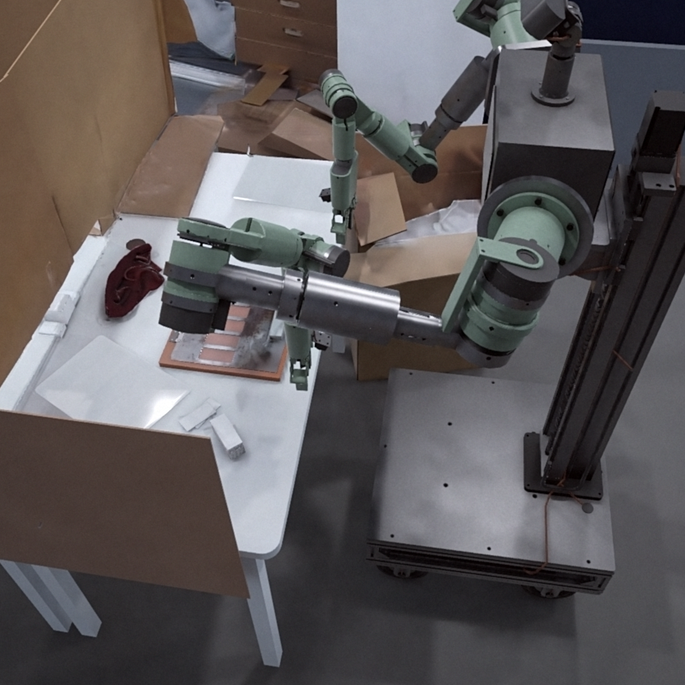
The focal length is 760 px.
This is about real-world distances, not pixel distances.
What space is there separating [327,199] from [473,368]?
1.12m

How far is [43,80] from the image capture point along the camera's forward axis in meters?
1.57

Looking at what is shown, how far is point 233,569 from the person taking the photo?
1447 mm

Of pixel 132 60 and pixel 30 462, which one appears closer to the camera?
pixel 30 462

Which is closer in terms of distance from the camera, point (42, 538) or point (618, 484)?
point (42, 538)

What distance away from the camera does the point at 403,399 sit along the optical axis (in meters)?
2.08

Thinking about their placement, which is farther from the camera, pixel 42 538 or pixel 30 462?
pixel 42 538

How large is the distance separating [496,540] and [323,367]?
100.9 centimetres

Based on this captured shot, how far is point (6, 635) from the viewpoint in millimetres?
2039

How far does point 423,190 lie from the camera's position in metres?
2.38

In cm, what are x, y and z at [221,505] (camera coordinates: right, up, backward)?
(-20.1, -27.0, -125.9)

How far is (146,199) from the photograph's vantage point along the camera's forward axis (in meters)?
2.06

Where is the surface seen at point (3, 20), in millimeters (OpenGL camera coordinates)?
(-959, 910, -2155)

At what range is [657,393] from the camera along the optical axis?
100.34 inches

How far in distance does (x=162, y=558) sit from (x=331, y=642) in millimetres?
744

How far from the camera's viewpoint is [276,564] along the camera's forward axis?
2164 mm

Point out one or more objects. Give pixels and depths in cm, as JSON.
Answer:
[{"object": "white rectangular block", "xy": [230, 439], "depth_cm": 151.6}, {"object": "dark red towel", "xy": [133, 289], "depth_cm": 181.7}, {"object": "translucent plastic sheet", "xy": [94, 395], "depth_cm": 163.3}]

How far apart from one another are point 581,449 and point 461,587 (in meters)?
0.58
